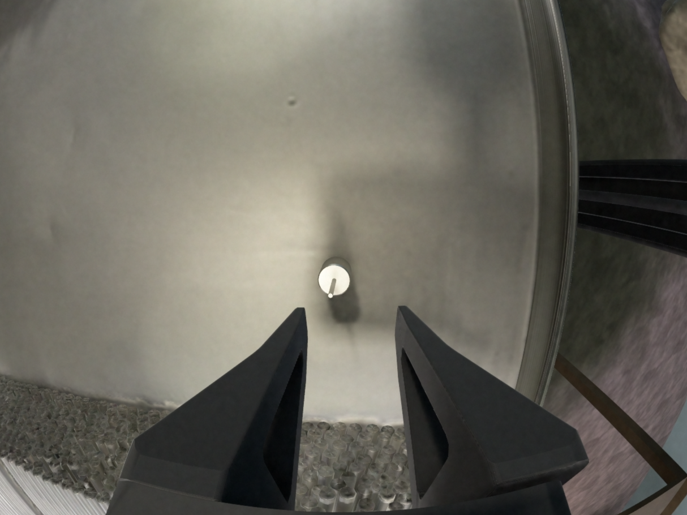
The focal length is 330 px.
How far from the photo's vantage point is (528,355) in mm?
182

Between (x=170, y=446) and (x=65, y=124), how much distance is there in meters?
0.247

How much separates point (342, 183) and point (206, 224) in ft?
0.272

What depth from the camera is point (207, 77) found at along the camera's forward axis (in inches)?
6.46

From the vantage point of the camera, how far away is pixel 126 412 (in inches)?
8.04

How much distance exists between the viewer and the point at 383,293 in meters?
0.188

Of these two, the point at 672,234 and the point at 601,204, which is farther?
the point at 601,204

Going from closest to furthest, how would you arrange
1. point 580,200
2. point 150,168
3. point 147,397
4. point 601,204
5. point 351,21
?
point 351,21, point 150,168, point 147,397, point 601,204, point 580,200

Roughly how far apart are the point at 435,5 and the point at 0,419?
44.9 cm

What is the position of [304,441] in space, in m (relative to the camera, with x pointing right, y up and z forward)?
(-0.024, -0.117, 0.188)

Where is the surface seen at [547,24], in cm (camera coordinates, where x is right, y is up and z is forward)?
(11.3, 12.9, 12.6)

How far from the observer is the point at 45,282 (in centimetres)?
18.9

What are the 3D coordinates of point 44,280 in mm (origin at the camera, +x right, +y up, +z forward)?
(-240, -18, 189)

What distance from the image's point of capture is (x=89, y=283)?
0.628 feet

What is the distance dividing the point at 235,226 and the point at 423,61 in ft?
0.465

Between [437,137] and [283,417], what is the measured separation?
15.3cm

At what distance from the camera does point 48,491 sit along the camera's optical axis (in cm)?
11.9

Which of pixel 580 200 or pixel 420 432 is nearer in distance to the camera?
pixel 420 432

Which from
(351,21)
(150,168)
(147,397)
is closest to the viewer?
(351,21)

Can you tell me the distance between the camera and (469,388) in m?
0.059

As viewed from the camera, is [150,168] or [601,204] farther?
[601,204]

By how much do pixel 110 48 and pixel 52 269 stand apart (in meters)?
0.170

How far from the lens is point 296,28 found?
157 millimetres
